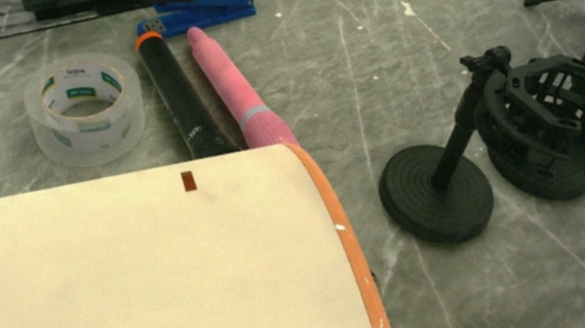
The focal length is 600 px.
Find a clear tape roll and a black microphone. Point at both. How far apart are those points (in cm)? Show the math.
Clear tape roll: pixel (62, 92), depth ≈ 62.6 cm
Black microphone: pixel (173, 88), depth ≈ 62.3 cm
Difference in the image plane ≈ 11.8 cm
Depth difference = 62.6 - 62.3 = 0.3 cm
Total distance = √(difference in the image plane² + depth difference²) = √(11.8² + 0.3²) = 11.8 cm
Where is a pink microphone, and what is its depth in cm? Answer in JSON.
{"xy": [254, 116], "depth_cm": 59.9}
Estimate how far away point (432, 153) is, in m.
0.610
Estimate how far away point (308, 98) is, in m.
0.678
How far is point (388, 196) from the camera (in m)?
0.571
